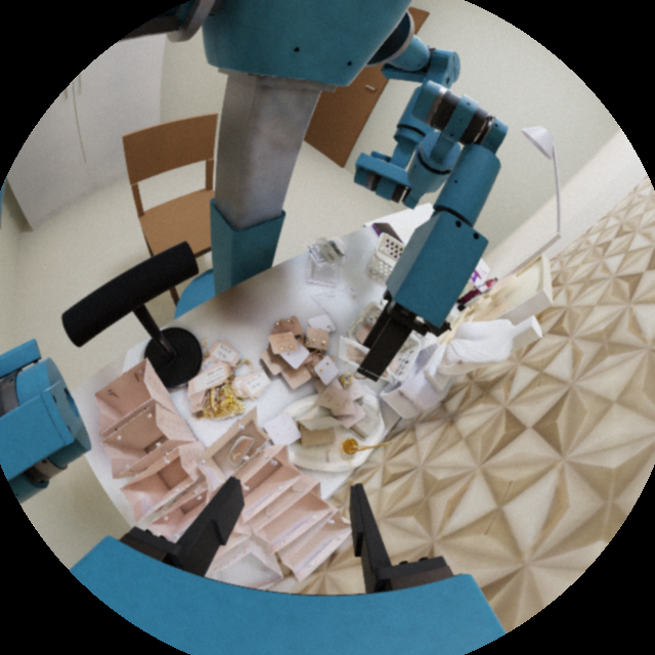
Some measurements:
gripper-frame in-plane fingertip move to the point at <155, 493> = Left: 236 millimeters, then down: 141 millimeters.
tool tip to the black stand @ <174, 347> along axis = 263 millimeters.
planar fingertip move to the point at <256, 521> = Left: 71 millimeters, then down: 143 millimeters.
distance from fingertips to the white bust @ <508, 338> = 341 millimeters.
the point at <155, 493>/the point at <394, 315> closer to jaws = The point at <394, 315>.
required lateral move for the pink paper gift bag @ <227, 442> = Left.
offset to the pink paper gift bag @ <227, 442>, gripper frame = Left: 153 millimeters, then down: 92 millimeters, then forward: 244 millimeters.
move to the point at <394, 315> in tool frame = Right: 76 millimeters, then up: 116 millimeters, then forward: 72 millimeters.
